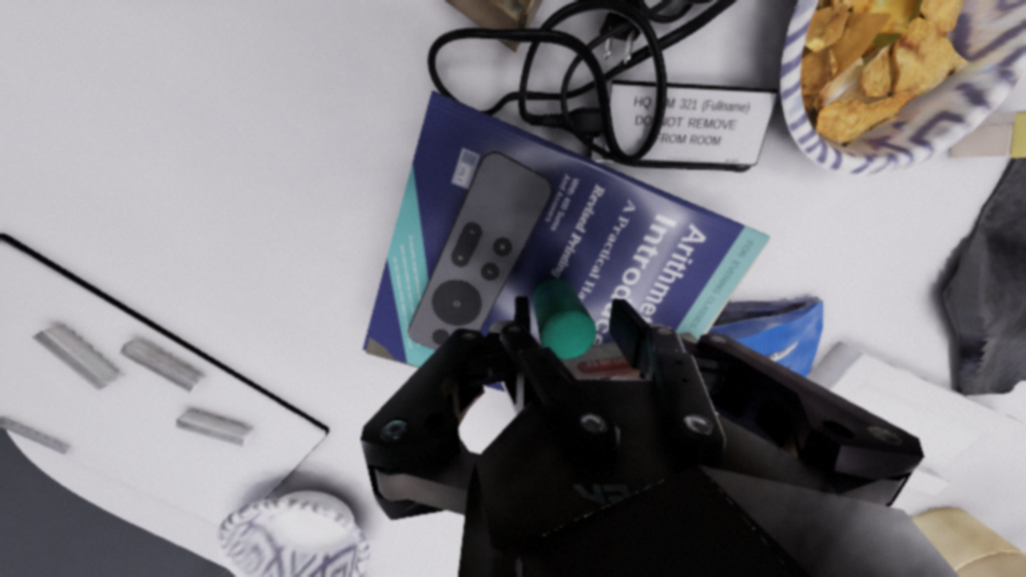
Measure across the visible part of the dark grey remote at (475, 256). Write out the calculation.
True size ~ 13.8 cm
Opposite edges: (430, 348), (522, 164)
Size in pixels = sqrt((522 - 430)**2 + (348 - 164)**2) = 206 px
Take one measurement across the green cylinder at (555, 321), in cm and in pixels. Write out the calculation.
True size ~ 2.9 cm
Opposite edges: (538, 330), (585, 307)
Size in pixels = sqrt((585 - 538)**2 + (330 - 307)**2) = 52 px
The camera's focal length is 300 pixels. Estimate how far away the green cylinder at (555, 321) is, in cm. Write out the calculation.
Depth = focal length * true size / size in pixels = 300 * 2.9 / 52 = 16.7 cm
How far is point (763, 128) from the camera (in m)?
0.19
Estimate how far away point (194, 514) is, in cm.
34.5
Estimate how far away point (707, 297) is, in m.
0.21
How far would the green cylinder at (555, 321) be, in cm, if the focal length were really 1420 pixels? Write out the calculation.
Depth = focal length * true size / size in pixels = 1420 * 2.9 / 52 = 79.2 cm
